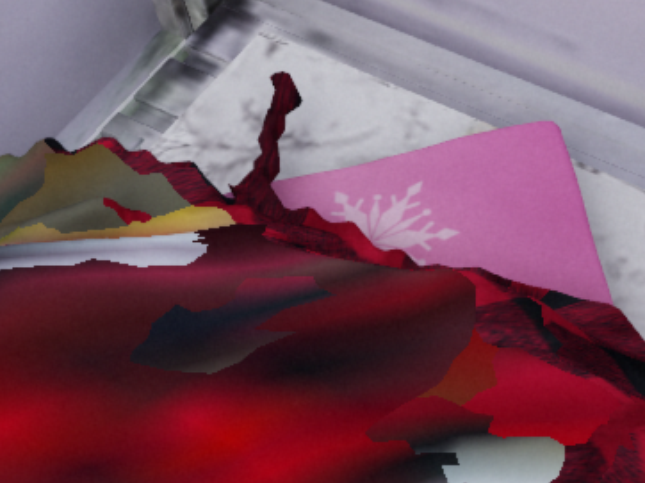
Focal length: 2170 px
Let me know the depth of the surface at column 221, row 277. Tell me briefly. The camera is 0.574 metres from the surface at column 221, row 277.
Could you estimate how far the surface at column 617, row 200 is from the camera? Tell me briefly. Depth: 0.689 metres.
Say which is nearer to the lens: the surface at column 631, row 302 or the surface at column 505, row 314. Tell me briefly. The nearer one is the surface at column 505, row 314.
